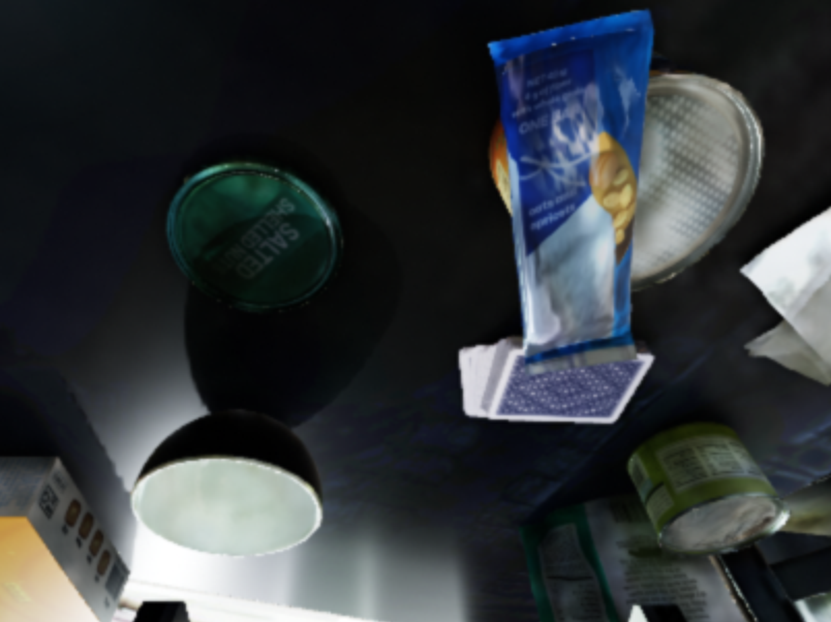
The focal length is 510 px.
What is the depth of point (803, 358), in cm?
32.6
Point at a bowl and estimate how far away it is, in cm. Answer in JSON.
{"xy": [220, 501], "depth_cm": 36.1}
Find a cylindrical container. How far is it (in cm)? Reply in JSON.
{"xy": [718, 98], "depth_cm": 16.5}
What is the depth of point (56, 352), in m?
0.31
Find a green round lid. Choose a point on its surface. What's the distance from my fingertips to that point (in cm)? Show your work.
Where the fingertips would meet: pixel (406, 576), depth: about 11.1 cm
Green round lid: pixel (267, 246), depth: about 25.7 cm
Forward = object depth - fingertip depth = 25.7 - 11.1 = 14.6 cm
Right of the fingertips: about -6.5 cm
Down from the fingertips: about -9.8 cm
Distance = sqrt(forward^2 + right^2 + down^2) = sqrt(14.6^2 + (-6.5)^2 + (-9.8)^2) = 18.7 cm
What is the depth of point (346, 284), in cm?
28.0
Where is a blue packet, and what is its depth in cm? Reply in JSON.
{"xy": [579, 87], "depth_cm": 15.3}
